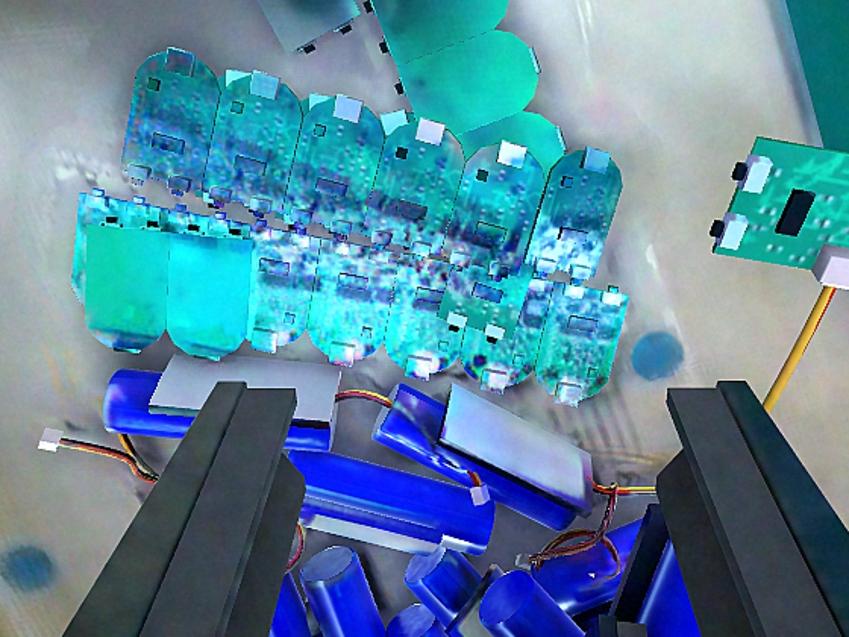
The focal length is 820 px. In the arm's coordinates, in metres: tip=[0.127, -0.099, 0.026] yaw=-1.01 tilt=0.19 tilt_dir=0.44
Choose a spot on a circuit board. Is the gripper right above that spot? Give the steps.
Circuit board: at (331, 160)
Where the gripper would land: (464, 245)
Gap right in the image ≈ -0.039 m
Gap up in the image ≈ 0.026 m
Image right, in the arm's axes = (cos(yaw), sin(yaw)) = (cos(-1.01), sin(-1.01)) = (0.532, -0.847)
Image up, in the arm's axes = (-sin(yaw), cos(yaw)) = (0.847, 0.532)
Move = gap right × image right + gap up × image up = -0.039 × (0.532, -0.847) + 0.026 × (0.847, 0.532) = (0.001, 0.047) m
New position = tip + move = (0.127, -0.099) + (0.001, 0.047) = (0.128, -0.052) m
Length of the move = √(0.001² + 0.047²) = 0.047 m
Lined up (within 0.02 m)? 0.047 ≥ 0.02, so no
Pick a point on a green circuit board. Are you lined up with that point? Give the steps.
Green circuit board: at (790, 185)
Where the gripper would land: (464, 245)
Gap right in the image ≈ 0.057 m
Gap up in the image ≈ 0.033 m
Image right, in the arm's axes = (cos(yaw), sin(yaw)) = (cos(-1.01), sin(-1.01)) = (0.532, -0.847)
Image up, in the arm's axes = (-sin(yaw), cos(yaw)) = (0.847, 0.532)
Move = gap right × image right + gap up × image up = 0.057 × (0.532, -0.847) + 0.033 × (0.847, 0.532) = (0.058, -0.031) m
New position = tip + move = (0.127, -0.099) + (0.058, -0.031) = (0.185, -0.130) m
Length of the move = √(0.058² + (-0.031)²) = 0.066 m
Lined up (within 0.02 m)? 0.066 ≥ 0.02, so no
